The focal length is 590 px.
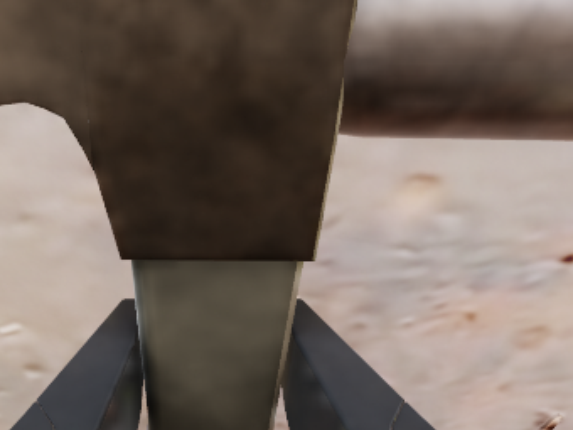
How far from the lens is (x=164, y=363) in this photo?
100 mm

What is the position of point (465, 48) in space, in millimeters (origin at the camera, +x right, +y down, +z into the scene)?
(20, -19, 75)

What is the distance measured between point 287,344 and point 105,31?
0.198 ft

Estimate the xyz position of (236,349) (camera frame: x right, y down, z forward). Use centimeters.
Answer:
(-0.9, 2.3, 10.0)

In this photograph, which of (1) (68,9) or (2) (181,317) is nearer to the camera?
(1) (68,9)

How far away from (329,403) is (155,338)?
3.0 centimetres

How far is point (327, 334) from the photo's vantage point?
104 mm

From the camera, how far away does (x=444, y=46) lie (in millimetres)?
74

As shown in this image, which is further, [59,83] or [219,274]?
[219,274]

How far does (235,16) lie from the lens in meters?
0.069

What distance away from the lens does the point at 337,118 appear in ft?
0.256

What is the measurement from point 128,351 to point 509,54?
0.068m

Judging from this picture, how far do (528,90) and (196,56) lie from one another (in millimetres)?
41

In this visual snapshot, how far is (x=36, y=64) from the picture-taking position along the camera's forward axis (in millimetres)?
68

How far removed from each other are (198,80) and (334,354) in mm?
50

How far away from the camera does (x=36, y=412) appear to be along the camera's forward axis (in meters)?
0.077

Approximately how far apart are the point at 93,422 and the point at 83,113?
4.1 centimetres

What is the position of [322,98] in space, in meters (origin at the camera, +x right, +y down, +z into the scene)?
(0.004, -0.014, 0.076)

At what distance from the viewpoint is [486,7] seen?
74 millimetres

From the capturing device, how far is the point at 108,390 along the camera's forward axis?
83mm
